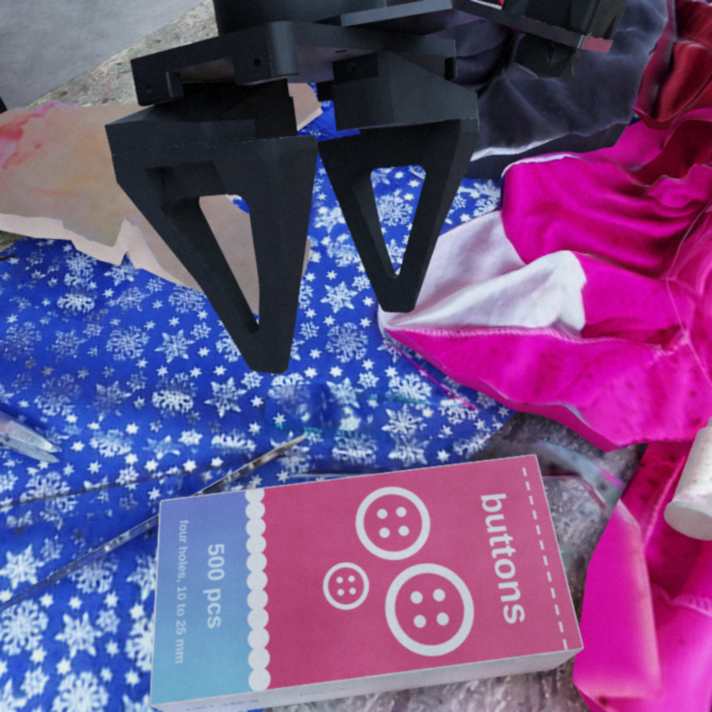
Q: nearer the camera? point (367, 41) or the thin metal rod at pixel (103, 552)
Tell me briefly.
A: Point (367, 41).
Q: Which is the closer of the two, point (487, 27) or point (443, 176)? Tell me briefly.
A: Point (443, 176) is closer to the camera.
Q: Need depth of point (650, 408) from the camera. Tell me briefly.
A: 38.8cm from the camera.
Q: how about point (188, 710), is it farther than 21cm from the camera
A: yep
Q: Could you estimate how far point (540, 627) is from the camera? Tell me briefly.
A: 30.0cm.
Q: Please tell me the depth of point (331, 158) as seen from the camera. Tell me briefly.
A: Point (331, 158) sits about 29.7cm away.
